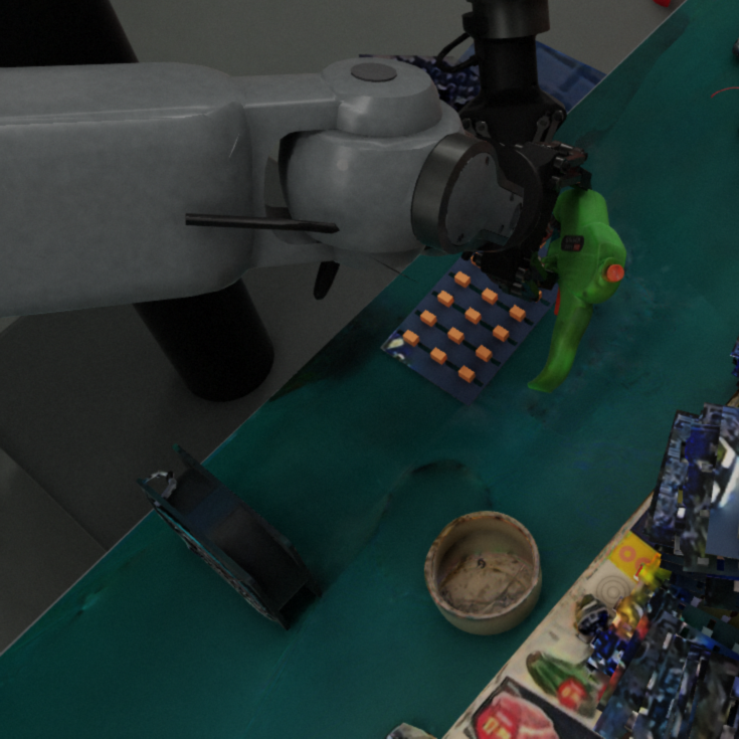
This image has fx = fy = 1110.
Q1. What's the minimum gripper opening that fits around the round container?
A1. 3.3 inches

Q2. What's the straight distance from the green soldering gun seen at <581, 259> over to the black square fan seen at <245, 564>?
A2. 12.4 inches

